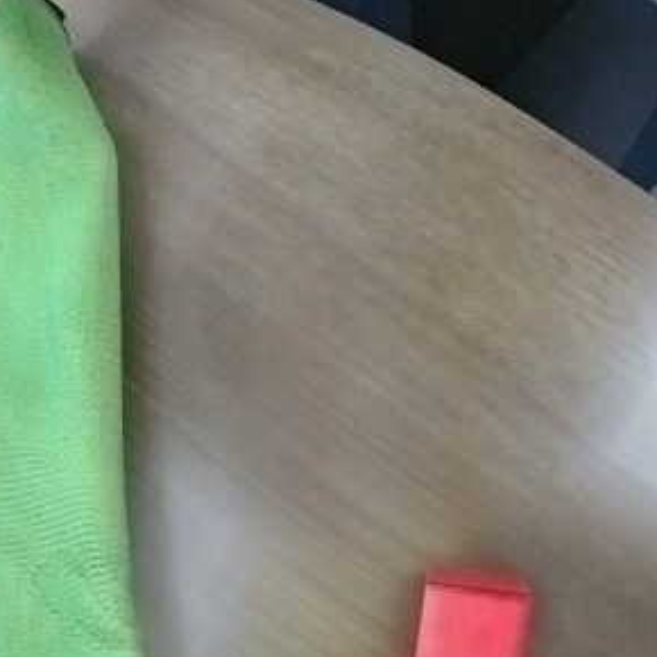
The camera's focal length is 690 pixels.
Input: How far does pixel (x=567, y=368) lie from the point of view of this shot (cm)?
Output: The camera is 20.4 centimetres from pixel (x=567, y=368).
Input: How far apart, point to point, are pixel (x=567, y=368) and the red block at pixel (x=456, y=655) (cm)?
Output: About 9.4 centimetres.
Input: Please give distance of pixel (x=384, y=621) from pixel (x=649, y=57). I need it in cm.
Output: Around 84.8 centimetres.
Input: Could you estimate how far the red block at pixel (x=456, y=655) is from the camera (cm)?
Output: About 17.0 centimetres.
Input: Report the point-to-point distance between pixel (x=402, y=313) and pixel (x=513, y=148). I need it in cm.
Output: About 6.7 centimetres apart.
